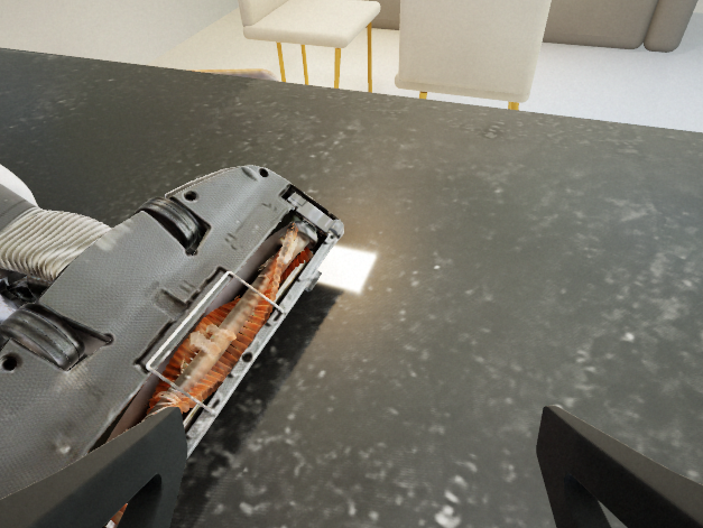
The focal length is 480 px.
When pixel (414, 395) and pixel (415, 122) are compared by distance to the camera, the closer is pixel (414, 395).
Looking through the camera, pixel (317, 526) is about 24.2 centimetres away.
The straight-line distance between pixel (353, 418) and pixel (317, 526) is 6.0 centimetres.
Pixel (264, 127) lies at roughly 54.0 centimetres from the camera.
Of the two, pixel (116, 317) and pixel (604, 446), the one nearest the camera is pixel (604, 446).
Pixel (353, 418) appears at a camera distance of 28.3 centimetres.
